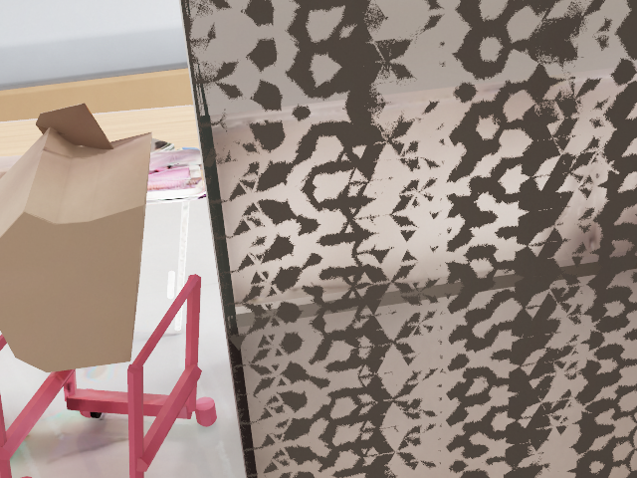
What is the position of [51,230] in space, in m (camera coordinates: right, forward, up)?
(-0.469, 1.728, 0.015)

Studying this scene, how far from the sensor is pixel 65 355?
6.147ft

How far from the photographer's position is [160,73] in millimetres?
3494

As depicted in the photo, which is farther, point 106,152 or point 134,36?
point 134,36

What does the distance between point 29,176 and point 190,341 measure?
543 millimetres

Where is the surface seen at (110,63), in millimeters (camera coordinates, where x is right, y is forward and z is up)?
(-726, 3444, 614)

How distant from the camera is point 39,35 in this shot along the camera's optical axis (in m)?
3.37

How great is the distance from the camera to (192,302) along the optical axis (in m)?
2.11

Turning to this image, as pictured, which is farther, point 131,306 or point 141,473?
point 141,473

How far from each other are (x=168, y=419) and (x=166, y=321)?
0.26m

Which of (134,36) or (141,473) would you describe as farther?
(134,36)

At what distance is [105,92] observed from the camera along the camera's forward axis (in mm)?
3474

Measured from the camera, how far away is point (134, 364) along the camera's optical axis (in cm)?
183.9

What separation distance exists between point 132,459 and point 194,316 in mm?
332

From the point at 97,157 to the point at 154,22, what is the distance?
5.240 ft

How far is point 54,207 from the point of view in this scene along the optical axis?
1762mm

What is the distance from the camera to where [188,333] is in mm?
2168

